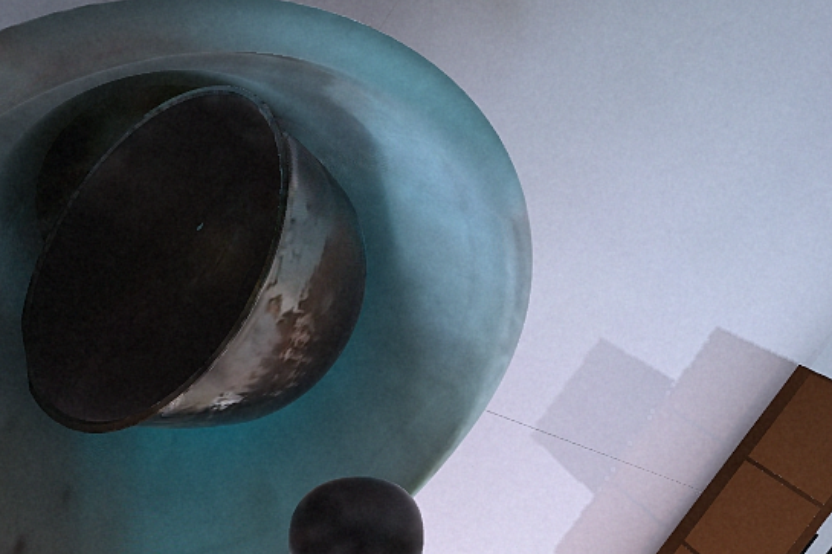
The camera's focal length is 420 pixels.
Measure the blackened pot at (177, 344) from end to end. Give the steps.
True size: about 24.1 cm
Endpoints: (56, 421), (317, 160)
Size in pixels = sqrt((317 - 56)^2 + (421 - 160)^2) = 369 px
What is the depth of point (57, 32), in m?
0.12
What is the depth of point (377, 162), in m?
0.33
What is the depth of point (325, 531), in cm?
8.4
